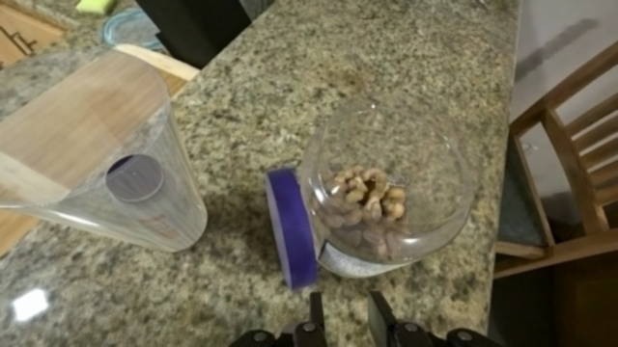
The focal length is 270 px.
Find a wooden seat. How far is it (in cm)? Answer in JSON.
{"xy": [519, 200], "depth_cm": 75.0}
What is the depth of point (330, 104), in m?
0.420
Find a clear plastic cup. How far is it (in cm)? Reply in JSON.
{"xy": [98, 116], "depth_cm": 21.1}
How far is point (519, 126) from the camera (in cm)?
87.9
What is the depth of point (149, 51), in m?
0.588
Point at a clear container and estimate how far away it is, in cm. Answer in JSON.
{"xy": [379, 148], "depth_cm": 28.1}
